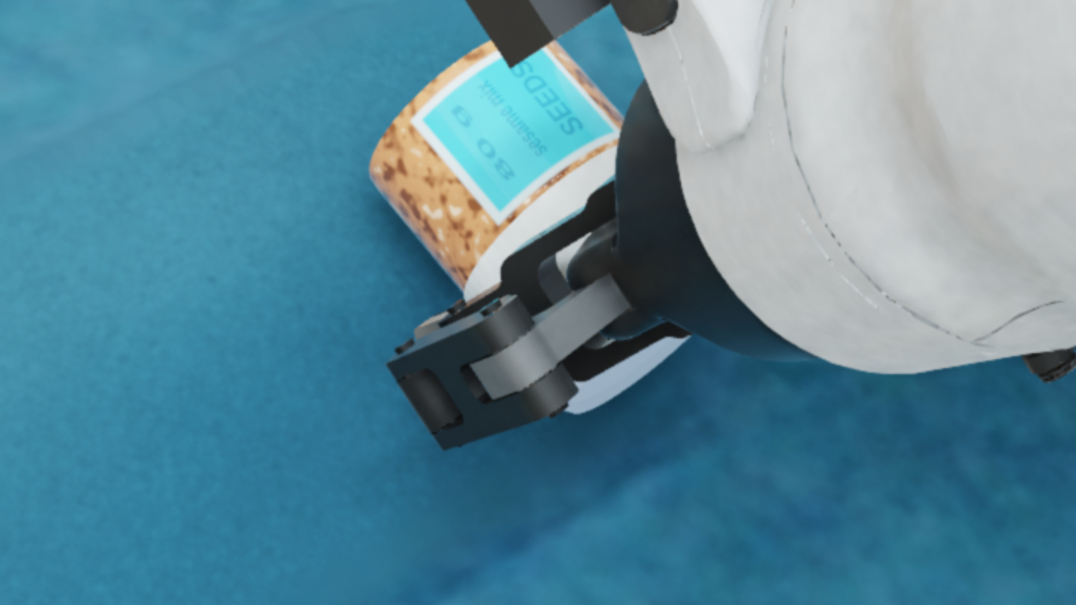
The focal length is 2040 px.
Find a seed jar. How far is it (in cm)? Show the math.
Location: (519, 134)
Edges: (406, 225), (576, 62)
Size in pixels = √((576 - 406)² + (225 - 62)²) = 236 px
Physical size ≈ 6.2 cm
Distance from the camera = focal length · physical size / size in pixels = 2040 · 6.2 / 236 = 53.6 cm
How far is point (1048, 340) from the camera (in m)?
0.341
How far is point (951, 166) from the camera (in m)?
0.301
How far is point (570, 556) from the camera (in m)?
0.530
